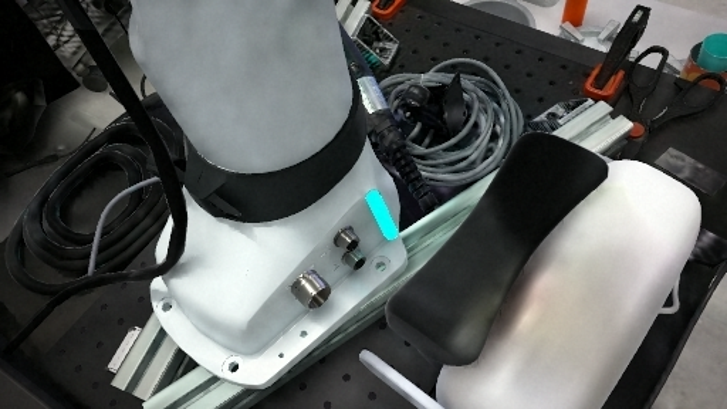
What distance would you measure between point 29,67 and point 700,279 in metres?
1.714

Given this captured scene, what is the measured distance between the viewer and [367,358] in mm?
312

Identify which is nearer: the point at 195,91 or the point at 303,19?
the point at 303,19

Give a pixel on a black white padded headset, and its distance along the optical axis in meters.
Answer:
[499,291], 0.285 meters

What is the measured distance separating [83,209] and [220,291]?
12.17 inches

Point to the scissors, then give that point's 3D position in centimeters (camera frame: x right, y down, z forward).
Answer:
(639, 137), at (25.8, -6.3, 51.3)

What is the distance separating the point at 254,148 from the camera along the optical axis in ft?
1.005

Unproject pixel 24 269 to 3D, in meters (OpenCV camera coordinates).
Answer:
(-0.347, 0.066, 0.562)

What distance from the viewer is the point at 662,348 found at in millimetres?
425

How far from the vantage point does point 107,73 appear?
0.263 m

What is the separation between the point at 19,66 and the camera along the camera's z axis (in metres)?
1.527

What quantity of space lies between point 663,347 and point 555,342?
212 millimetres

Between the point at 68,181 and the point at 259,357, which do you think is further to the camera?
the point at 68,181

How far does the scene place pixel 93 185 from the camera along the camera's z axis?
0.606m

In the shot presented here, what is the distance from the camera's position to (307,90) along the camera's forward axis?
0.945 feet

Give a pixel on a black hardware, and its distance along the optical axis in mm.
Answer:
(425,100), 535 mm

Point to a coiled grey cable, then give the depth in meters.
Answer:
(474, 95), 0.538 meters

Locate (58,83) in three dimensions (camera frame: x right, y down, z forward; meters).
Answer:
(-0.954, -0.380, 1.719)

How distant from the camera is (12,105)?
1.539 meters

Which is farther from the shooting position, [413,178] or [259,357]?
[413,178]

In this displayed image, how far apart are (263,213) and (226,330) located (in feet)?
0.305
